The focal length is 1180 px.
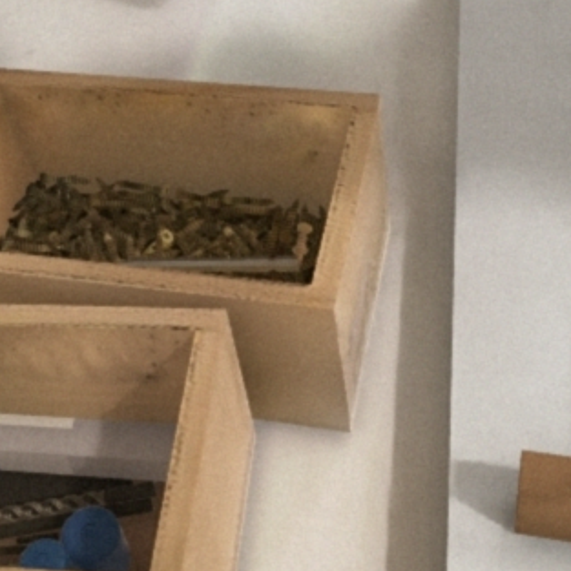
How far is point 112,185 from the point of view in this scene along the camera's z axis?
1.669 feet

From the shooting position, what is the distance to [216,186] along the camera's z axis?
19.62 inches

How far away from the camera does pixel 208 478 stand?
1.218 ft

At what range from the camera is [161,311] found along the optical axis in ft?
1.29

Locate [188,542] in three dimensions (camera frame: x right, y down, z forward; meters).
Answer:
(-0.028, 0.074, 0.346)

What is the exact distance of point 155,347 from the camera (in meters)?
0.40

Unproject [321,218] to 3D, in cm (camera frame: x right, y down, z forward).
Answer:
(1.5, -2.8, 49.0)

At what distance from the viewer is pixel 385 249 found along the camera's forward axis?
1.645 ft

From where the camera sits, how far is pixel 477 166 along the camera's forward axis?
48.8cm

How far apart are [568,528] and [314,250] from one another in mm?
149

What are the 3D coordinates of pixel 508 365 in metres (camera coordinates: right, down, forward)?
(0.078, 0.028, 0.430)

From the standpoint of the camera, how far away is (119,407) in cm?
43.1

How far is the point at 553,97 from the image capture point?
1.665 feet
